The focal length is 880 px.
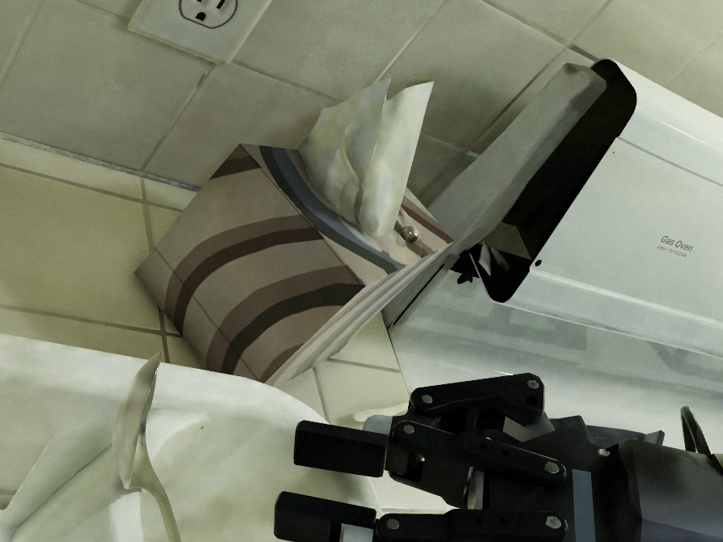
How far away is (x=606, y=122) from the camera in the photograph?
62.9cm

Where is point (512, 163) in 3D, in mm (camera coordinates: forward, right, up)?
(606, 103, 74)

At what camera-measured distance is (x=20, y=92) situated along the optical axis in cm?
53.7

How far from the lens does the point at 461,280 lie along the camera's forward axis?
0.654 m

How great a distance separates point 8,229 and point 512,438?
31.8cm

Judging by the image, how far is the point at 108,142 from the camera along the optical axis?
586mm

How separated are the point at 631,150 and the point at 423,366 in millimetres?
238

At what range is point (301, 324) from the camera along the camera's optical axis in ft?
1.606

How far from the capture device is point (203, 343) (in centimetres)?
53.3

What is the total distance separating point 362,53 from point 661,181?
21.9 cm

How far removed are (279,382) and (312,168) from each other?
0.461 ft

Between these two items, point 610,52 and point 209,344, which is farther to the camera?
point 610,52

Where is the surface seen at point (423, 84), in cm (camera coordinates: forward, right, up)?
(47.2, 3.3, 10.0)

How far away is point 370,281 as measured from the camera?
18.34 inches

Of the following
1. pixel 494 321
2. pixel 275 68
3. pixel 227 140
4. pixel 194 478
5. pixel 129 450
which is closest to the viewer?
pixel 129 450

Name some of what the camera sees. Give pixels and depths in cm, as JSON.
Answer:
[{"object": "striped tissue box", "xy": [277, 263], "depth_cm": 48.7}, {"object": "large silver spoon", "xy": [125, 451], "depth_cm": 29.8}]

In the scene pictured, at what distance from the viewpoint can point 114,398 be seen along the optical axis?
34.8cm

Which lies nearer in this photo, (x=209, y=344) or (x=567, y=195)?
(x=209, y=344)
